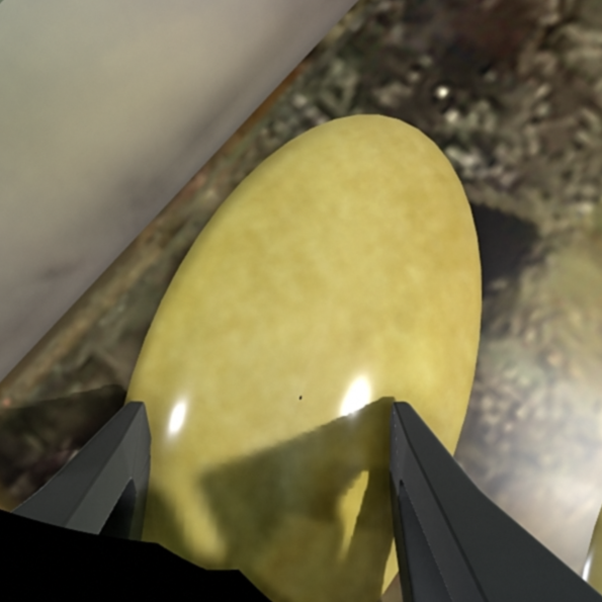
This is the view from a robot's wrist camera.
Operator: Depth reading at the surface at (593,146)? Use a full sentence.
Robot: The camera's distance to the surface at (593,146) comes out to 15cm.
Operator: camera to the surface at (482,222) distance pls
Use a full sentence.
Robot: From the lens, the surface at (482,222) is about 14cm away.
Operator: am i right that the surface at (75,114) is further from camera than the surface at (85,425)
Return a boolean.
Robot: False
Operator: Determine whether the surface at (130,182) or the surface at (422,15) is closer to the camera. Use a full sentence.
Robot: From the camera's viewpoint, the closer of the surface at (130,182) and the surface at (422,15) is the surface at (130,182).
Operator: distance between the surface at (593,146) and the surface at (422,15)? Use a full sentence.
Robot: The segment joining the surface at (593,146) and the surface at (422,15) has a length of 5cm.
Operator: Where along the depth axis is the surface at (134,143), counting from the camera? Use a full sentence.
Robot: From the look of it, the surface at (134,143) is 12cm from the camera.
